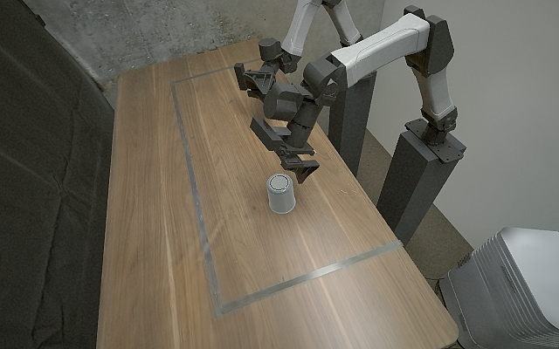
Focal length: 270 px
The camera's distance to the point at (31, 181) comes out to 0.713 m.
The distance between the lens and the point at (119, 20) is 1.221 m.
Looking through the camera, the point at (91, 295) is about 0.762 m away.
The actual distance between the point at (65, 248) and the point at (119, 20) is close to 1.019 m.
